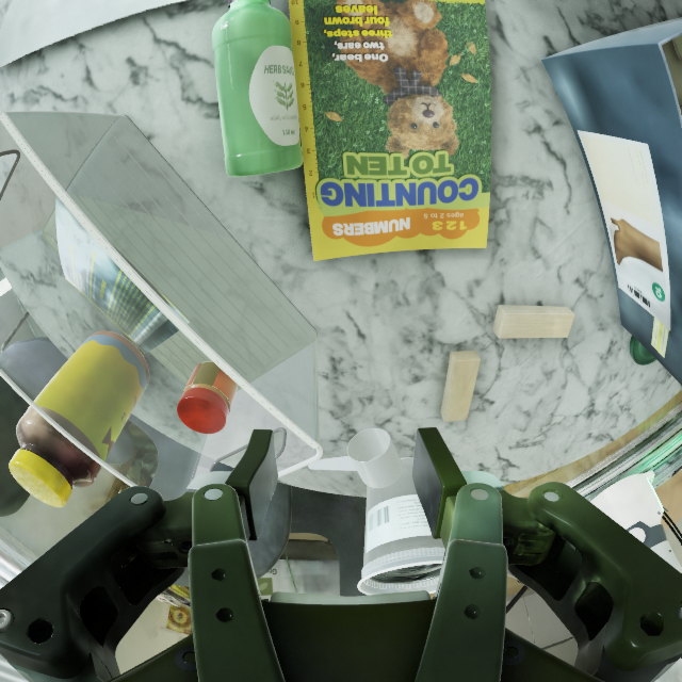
Query: I want to know how far the plastic scoop at (387, 464) is from the green bottle at (245, 132).
Result: About 30.2 cm
Query: I want to know how far the wooden block at (464, 387) is from the jar at (68, 458).
Result: About 33.2 cm
Query: I want to know how far the spot at (613, 255) is from the spot at (439, 104).
Result: About 20.1 cm
